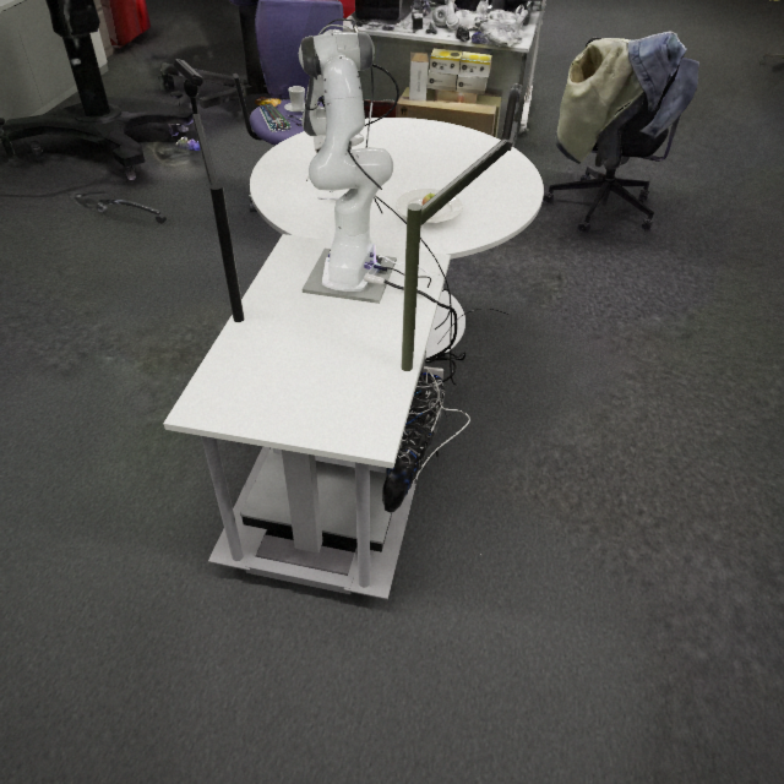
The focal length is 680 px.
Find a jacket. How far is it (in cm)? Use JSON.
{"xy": [600, 83], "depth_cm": 337.1}
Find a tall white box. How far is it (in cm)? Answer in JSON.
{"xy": [417, 69], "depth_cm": 415.6}
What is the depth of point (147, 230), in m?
3.849
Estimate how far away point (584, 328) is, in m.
3.303
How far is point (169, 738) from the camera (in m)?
1.935
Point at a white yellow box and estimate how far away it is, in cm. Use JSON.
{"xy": [482, 69], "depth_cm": 409.3}
